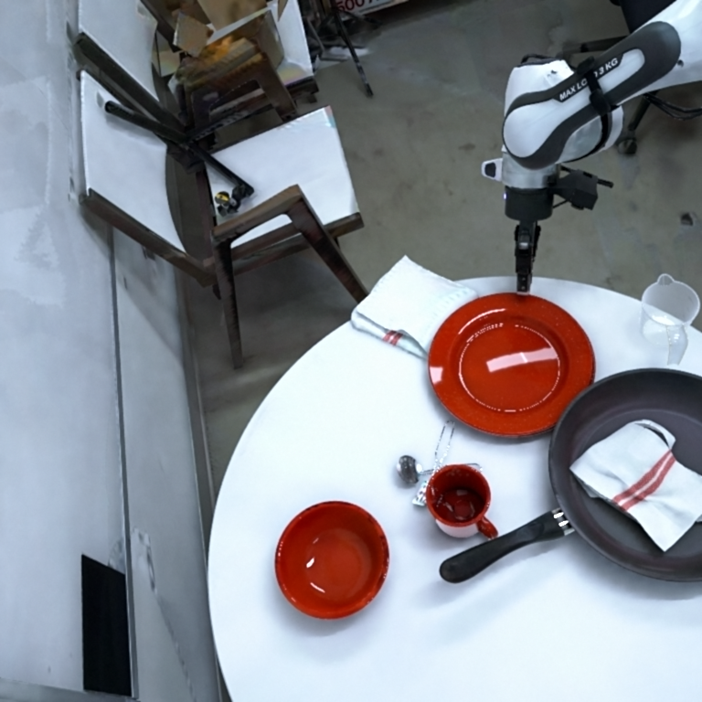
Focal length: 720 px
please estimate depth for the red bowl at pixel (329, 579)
106.7 centimetres
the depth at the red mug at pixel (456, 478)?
107.3 centimetres
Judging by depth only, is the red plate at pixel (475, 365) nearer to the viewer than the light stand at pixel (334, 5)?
yes
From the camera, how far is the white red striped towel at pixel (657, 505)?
101.4 centimetres
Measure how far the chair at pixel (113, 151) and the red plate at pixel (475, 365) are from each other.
106.5 centimetres
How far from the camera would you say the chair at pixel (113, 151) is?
172.4 centimetres
